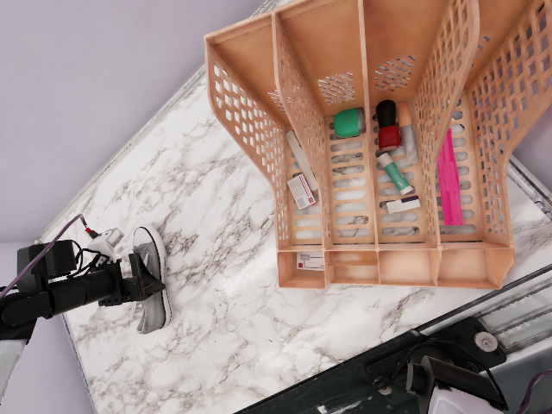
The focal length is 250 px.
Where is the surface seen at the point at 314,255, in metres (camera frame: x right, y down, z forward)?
(0.074, 0.094, 0.478)

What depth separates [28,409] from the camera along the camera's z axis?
63.7 centimetres

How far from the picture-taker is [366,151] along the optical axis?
0.46m

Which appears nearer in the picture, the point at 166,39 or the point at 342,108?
the point at 342,108

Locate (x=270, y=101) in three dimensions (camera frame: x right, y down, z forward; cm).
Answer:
(-1.0, -18.2, 42.4)

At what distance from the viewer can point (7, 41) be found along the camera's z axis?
409mm

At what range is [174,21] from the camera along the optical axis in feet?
1.70

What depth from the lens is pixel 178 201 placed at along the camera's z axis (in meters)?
0.63

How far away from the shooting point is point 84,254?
747 millimetres

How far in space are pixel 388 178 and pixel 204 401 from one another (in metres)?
0.63

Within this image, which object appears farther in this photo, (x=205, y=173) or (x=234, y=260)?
(x=205, y=173)

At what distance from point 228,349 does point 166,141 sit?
53.4 cm

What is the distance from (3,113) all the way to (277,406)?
80.6cm

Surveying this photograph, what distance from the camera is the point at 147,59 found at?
1.817ft

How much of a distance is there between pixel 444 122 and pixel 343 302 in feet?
1.12

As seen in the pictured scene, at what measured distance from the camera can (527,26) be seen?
25.5 cm
